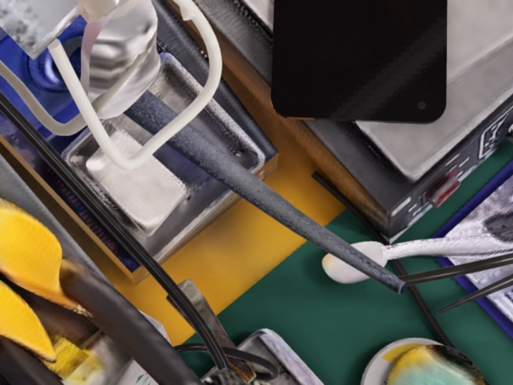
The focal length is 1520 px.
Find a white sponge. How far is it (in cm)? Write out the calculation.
Location: (157, 192)
Opposite edges: (115, 202), (156, 158)
Span in pixels = sqrt((156 - 115)^2 + (202 - 158)^2) = 60 px
Physical span ≈ 2.5 cm
Distance from the camera = focal length * physical span / span in pixels = 1520 * 2.5 / 60 = 63.3 cm
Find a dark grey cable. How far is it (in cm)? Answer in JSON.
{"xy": [231, 176], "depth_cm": 56.0}
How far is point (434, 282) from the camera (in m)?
0.683
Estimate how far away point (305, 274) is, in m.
0.684
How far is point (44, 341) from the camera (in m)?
0.532
